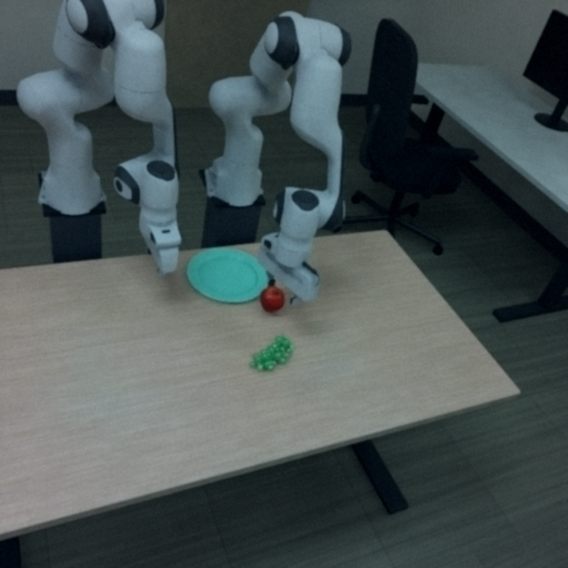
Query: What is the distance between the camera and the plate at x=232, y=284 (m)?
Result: Close to 1.72 m.
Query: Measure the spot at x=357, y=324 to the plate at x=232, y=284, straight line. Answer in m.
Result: I'd say 0.38 m.
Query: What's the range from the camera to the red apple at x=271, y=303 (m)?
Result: The camera is 1.62 m from the red apple at x=271, y=303.
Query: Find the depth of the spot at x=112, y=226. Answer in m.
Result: 2.91 m or so.
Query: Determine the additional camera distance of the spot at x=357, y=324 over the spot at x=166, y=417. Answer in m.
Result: Estimated 0.36 m.
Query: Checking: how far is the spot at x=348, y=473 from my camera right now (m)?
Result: 2.11 m.
